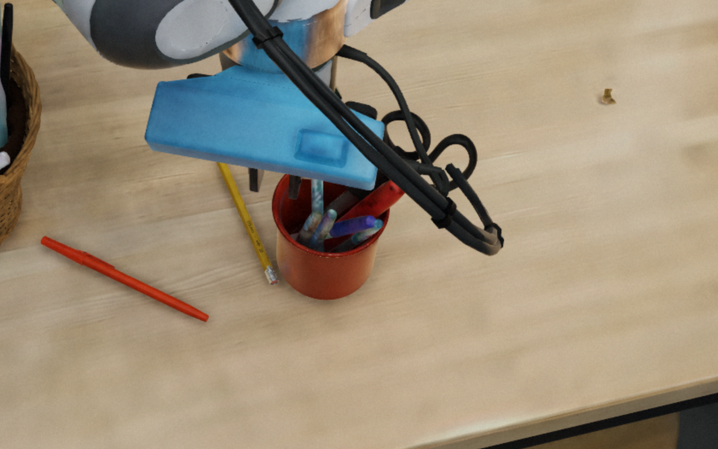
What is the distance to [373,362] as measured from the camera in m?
0.881

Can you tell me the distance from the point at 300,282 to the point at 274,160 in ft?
0.852

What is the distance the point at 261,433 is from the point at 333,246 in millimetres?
156

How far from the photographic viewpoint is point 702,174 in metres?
0.998

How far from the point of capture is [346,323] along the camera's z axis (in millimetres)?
896

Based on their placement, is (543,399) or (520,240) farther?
(520,240)

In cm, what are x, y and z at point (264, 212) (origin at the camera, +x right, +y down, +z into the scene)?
(-7.9, -1.0, 94.3)

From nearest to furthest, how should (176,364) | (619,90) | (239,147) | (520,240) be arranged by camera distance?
1. (239,147)
2. (176,364)
3. (520,240)
4. (619,90)

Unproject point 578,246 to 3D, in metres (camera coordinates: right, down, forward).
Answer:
(0.183, 0.018, 0.950)

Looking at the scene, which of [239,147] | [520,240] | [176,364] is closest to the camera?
[239,147]

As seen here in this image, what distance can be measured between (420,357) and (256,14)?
468 millimetres

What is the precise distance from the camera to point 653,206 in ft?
3.206

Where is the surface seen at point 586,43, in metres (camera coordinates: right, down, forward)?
(0.213, -0.169, 1.067)

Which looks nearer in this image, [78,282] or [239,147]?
[239,147]

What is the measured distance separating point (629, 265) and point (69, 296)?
1.499 feet

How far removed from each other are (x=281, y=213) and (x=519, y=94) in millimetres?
274

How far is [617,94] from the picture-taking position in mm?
1038

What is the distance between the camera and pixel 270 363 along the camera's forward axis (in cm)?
87.3

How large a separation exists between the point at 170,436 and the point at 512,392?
0.860 feet

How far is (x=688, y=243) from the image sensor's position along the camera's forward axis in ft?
3.150

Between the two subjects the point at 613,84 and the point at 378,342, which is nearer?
the point at 378,342

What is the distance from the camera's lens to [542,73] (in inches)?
41.10

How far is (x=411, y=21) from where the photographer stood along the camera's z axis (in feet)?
3.495
